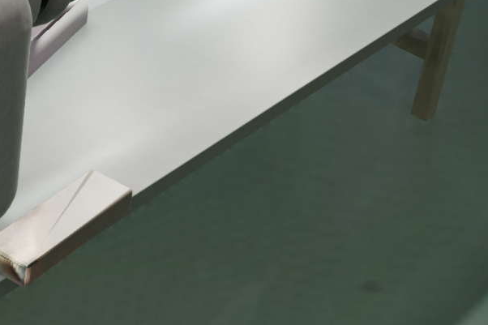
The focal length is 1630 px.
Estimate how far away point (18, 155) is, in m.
1.260
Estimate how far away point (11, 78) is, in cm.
119.9
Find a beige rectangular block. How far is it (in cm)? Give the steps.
Pixel: (100, 193)
Edge pixels: (40, 203), (73, 250)
Size in the image = √((73 - 40)² + (250 - 203)²) = 57 px
True size ≈ 6.7 cm
Distance from the camera = focal length · true size / size in the image = 1630 · 6.7 / 57 = 191.6 cm
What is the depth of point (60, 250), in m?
1.777
